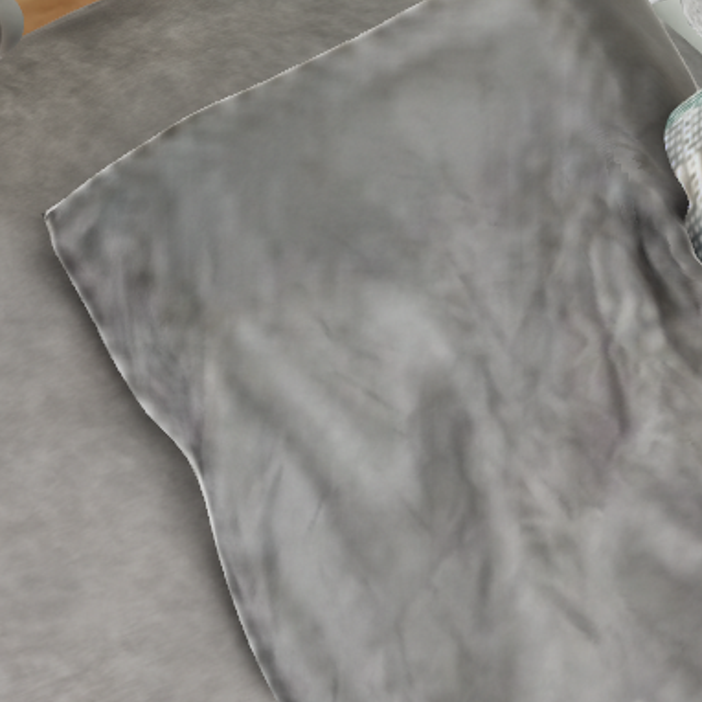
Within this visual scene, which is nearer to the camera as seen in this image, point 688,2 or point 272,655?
point 272,655

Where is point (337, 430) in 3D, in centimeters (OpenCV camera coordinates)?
(-0.8, 4.7, 189.9)

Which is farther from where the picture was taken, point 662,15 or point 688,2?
point 662,15

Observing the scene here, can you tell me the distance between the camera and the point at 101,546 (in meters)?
1.950

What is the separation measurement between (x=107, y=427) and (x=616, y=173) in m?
0.352

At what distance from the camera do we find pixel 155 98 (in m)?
2.129

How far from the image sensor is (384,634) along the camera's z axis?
1.896m

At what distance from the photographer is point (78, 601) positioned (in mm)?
1929

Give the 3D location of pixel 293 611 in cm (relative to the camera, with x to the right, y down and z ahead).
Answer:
(-3.5, 15.5, 192.4)

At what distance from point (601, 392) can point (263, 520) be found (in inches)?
8.60

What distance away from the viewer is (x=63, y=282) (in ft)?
6.586

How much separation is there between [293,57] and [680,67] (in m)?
0.294

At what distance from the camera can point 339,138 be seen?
1932mm

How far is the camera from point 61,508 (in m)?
1.951

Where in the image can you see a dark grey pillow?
[673,600]

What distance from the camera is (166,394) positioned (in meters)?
1.946

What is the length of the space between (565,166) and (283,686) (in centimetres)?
35.5

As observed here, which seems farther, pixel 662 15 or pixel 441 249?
pixel 662 15
